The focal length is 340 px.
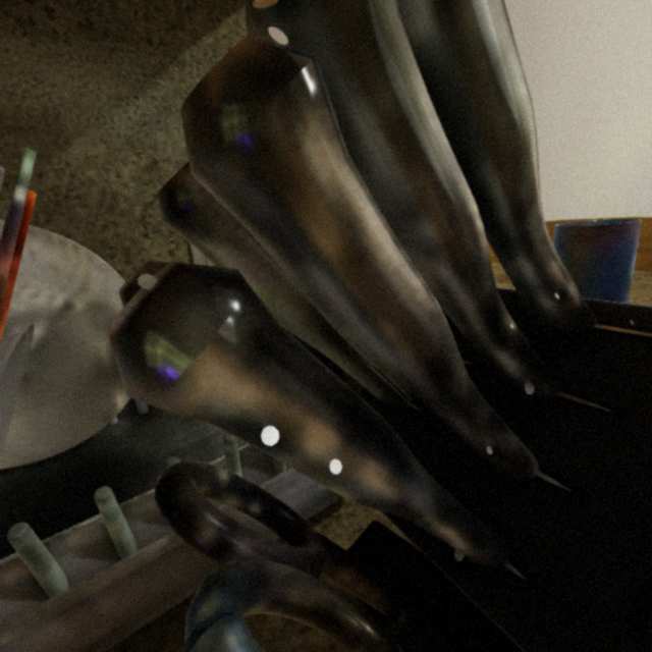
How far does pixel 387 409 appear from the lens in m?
0.147

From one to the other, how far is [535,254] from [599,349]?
0.132ft

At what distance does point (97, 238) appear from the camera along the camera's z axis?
0.496 metres

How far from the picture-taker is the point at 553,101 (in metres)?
1.036

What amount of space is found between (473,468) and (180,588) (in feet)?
0.673

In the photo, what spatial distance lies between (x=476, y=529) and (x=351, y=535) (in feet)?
0.790

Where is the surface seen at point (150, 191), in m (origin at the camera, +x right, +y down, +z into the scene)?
(-0.265, -0.204, 0.518)

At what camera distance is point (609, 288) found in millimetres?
343

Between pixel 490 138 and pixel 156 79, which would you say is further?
pixel 156 79

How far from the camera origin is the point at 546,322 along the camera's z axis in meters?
0.120

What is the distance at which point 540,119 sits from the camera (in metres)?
1.020

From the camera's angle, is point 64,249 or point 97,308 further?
point 97,308

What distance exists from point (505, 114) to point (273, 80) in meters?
0.061

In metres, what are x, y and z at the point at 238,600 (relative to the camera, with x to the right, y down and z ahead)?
(-0.018, 0.055, 0.069)

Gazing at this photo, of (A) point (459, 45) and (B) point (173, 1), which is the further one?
(B) point (173, 1)

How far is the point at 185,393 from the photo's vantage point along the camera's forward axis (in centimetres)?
3.3

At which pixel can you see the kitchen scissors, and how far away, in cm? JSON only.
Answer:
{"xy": [302, 561], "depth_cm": 10.6}

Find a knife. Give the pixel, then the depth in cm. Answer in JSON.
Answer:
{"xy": [245, 390], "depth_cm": 3.8}

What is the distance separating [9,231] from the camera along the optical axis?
0.545ft
